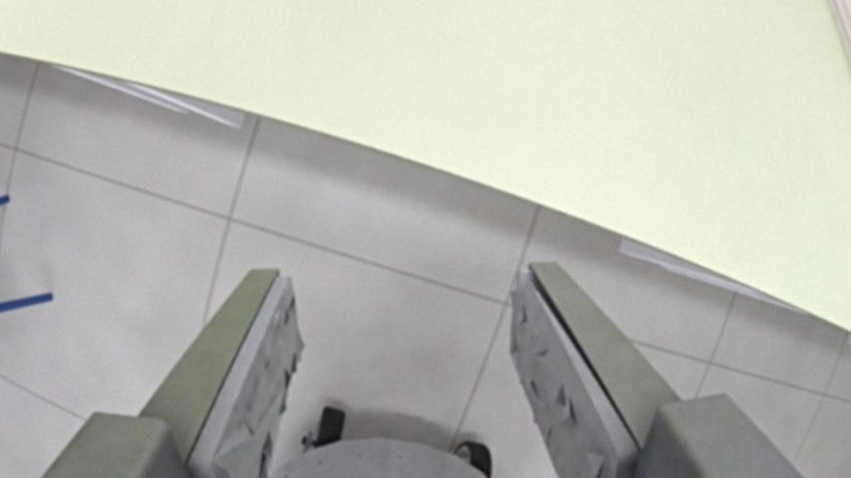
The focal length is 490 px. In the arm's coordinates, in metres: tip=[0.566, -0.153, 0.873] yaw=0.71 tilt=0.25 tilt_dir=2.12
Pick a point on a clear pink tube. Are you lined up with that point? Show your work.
Clear pink tube: at (845, 2)
Spot straight below the gripper: (376, 196)
Error right in the picture ≈ 0.337 m
Error up in the picture ≈ 0.163 m
Picture right, in the arm's axes = (cos(yaw), sin(yaw)) = (cos(0.71), sin(0.71)) = (0.758, 0.652)
Picture up, in the arm's axes = (-sin(yaw), cos(yaw)) = (-0.652, 0.758)
Move = error right × picture right + error up × picture up = 0.337 × (0.758, 0.652) + 0.163 × (-0.652, 0.758) = (0.149, 0.343) m
New position = tip + move = (0.566, -0.153) + (0.149, 0.343) = (0.715, 0.190) m
Distance to move = √(0.149² + 0.343²) = 0.374 m
Lined up (within 0.02 m)? 0.374 ≥ 0.02, so no
